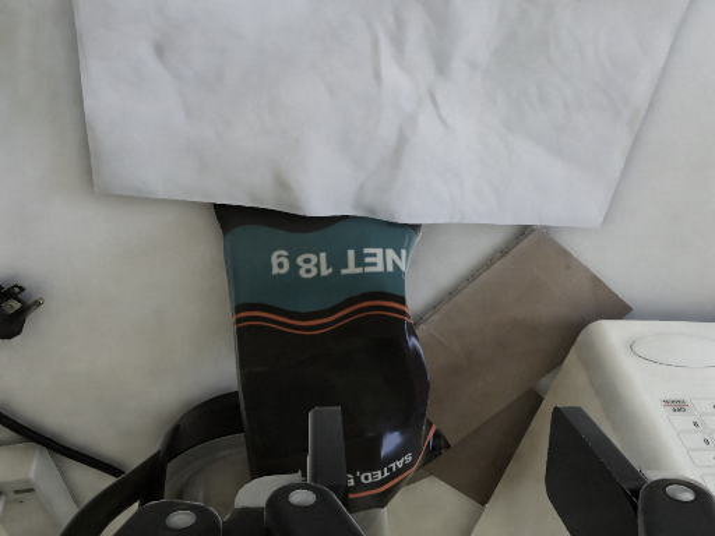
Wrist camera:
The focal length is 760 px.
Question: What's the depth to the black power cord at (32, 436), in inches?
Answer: about 19.4 inches

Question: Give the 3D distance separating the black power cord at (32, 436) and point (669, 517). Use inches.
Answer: about 18.2 inches

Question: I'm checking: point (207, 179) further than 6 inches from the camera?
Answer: yes

